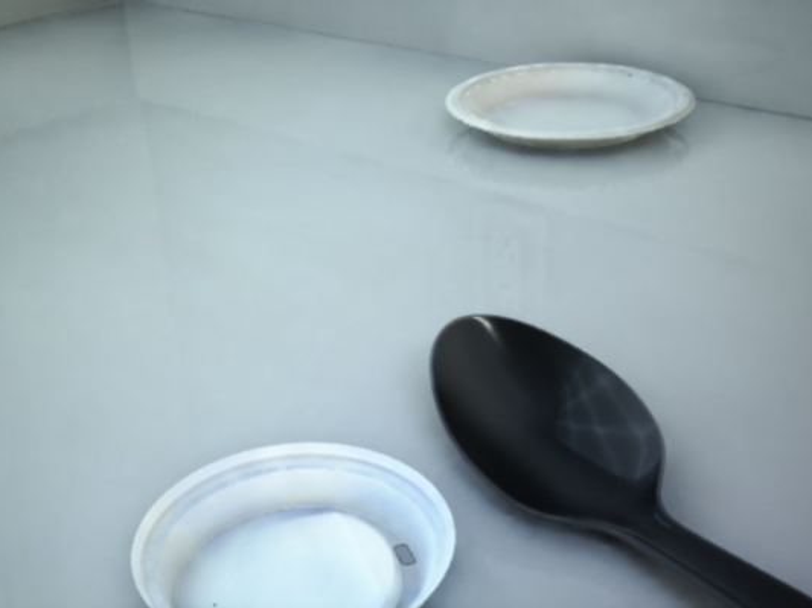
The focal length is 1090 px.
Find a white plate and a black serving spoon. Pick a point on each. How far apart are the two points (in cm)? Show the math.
White plate: pixel (486, 104), depth ~ 71.7 cm
Black serving spoon: pixel (512, 433), depth ~ 37.9 cm
Offset in the image plane ~ 18.0 cm
Depth offset = 71.7 - 37.9 = 33.8 cm
Total distance = sqrt(offset in the image plane**2 + depth offset**2) = sqrt(18.0**2 + 33.8**2) = 38.3 cm
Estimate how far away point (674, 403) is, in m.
0.401
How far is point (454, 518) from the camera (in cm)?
35.0
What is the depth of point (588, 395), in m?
0.377
